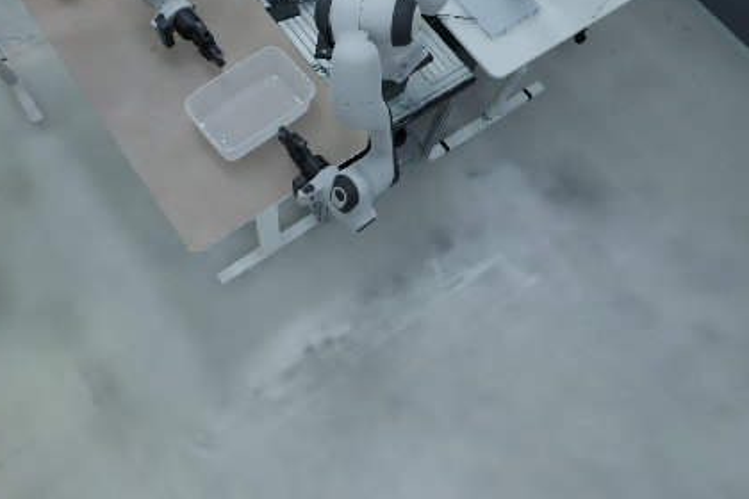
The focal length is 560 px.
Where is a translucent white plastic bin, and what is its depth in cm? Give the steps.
Pixel: (264, 79)
Edge pixels: (203, 134), (300, 69)
Size in the image = √((300 - 203)² + (134 - 69)²) = 117 px
True size ≈ 33.3 cm
Depth = focal length × true size / size in the image = 560 × 33.3 / 117 = 159.4 cm
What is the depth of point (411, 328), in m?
2.347
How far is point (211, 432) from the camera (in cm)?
213.7
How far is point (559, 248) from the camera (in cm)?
253.7
